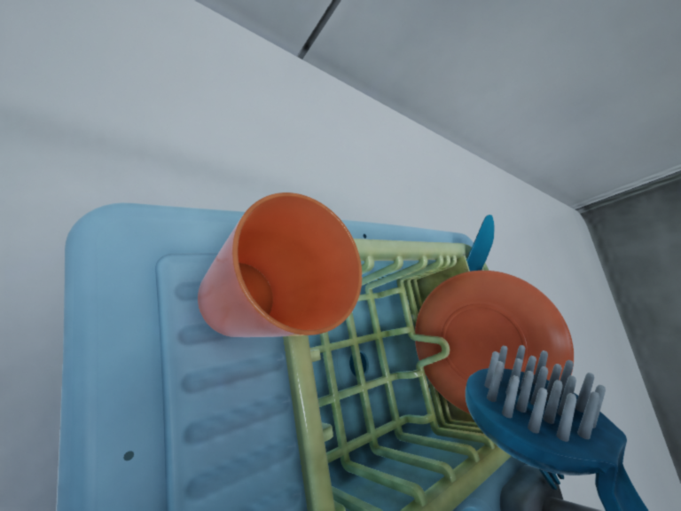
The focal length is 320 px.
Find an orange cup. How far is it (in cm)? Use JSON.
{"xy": [254, 280], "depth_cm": 13.2}
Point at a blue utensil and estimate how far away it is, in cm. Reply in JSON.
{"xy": [482, 252], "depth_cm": 23.6}
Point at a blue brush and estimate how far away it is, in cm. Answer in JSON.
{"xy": [571, 434], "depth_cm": 8.9}
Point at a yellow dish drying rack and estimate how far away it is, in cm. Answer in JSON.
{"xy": [314, 475], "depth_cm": 11.9}
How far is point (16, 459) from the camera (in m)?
0.149
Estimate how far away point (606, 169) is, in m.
0.675
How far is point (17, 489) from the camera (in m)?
0.146
